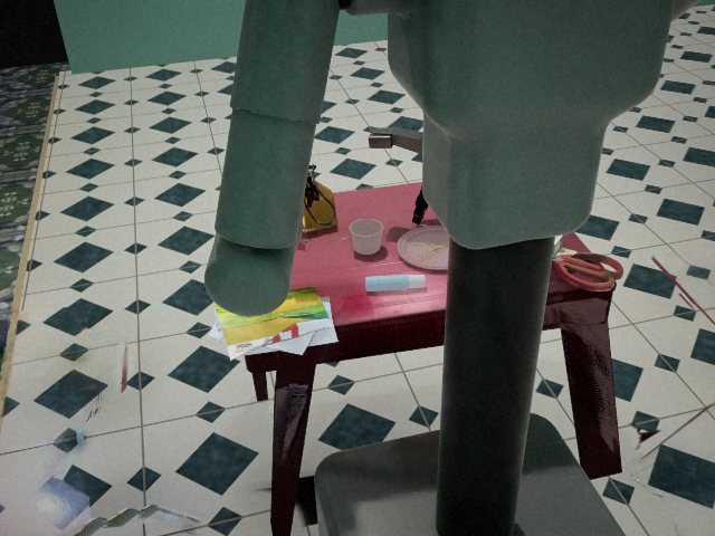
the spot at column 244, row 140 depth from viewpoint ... 0.714 m
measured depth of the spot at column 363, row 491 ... 1.329 m
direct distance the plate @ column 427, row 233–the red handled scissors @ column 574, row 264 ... 0.292 m
